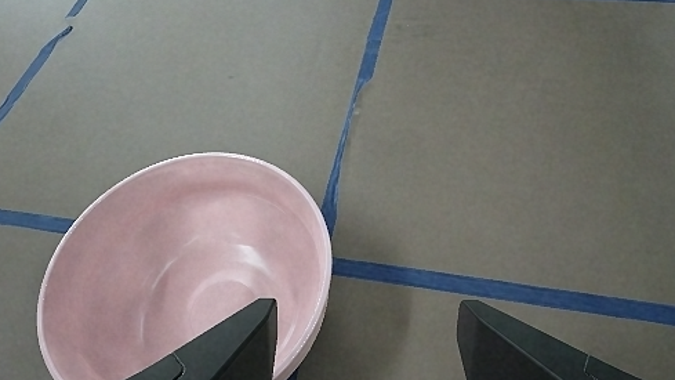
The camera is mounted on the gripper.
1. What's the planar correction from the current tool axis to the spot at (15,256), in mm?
left by 190mm, down by 45mm
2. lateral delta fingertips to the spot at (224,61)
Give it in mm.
left by 87mm
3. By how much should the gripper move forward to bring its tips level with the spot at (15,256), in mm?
159mm
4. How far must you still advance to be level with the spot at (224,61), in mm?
262mm
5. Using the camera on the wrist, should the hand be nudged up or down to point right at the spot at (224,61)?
up
